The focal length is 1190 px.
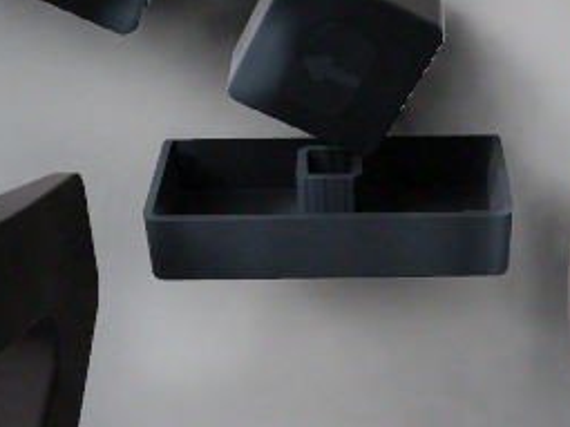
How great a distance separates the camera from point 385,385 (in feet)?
0.468

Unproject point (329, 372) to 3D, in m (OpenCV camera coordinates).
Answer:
(0.005, 0.019, 0.142)

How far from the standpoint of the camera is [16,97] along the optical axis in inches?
4.87

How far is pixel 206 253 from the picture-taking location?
114 mm

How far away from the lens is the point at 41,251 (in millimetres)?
98

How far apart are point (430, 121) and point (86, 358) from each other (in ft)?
0.137

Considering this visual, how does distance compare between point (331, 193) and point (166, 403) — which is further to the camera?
point (166, 403)

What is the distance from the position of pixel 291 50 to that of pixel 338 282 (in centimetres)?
3.5

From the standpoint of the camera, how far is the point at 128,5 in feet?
0.352

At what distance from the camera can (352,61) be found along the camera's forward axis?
4.29 inches

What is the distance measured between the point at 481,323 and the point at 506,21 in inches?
1.50

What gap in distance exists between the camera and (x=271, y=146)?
0.125 m

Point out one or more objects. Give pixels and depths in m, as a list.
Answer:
- keycap (329, 57): 0.109 m

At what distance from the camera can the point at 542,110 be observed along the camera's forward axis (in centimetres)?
12.1

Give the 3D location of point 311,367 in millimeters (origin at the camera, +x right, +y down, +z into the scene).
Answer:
(3, 18, 142)

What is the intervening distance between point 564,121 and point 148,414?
0.063 metres
